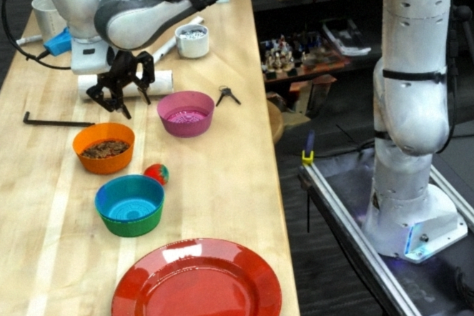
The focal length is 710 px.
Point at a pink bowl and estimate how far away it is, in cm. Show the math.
Position in the image: (184, 120)
Endpoints: (158, 114), (213, 114)
Apparent size = 213 - 158 = 55 px
True size ≈ 11.9 cm
Depth = focal length · true size / apparent size = 710 · 11.9 / 55 = 153.6 cm
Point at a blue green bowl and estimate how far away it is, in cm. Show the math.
Position in the image: (111, 203)
Endpoints: (95, 203), (164, 194)
Apparent size = √((164 - 95)² + (203 - 194)²) = 70 px
True size ≈ 11.9 cm
Depth = focal length · true size / apparent size = 710 · 11.9 / 70 = 120.7 cm
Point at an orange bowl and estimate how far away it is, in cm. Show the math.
Position in the image: (120, 130)
Endpoints: (77, 155), (134, 141)
Apparent size = √((134 - 77)² + (155 - 141)²) = 59 px
True size ≈ 11.9 cm
Depth = focal length · true size / apparent size = 710 · 11.9 / 59 = 143.2 cm
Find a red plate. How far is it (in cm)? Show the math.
Position in the image: (164, 307)
Endpoints: (111, 304), (281, 304)
Apparent size = 281 - 111 = 170 px
True size ≈ 25.8 cm
Depth = focal length · true size / apparent size = 710 · 25.8 / 170 = 107.8 cm
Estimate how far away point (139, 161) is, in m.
1.39
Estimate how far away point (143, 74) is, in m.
1.35
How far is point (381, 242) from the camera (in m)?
1.43
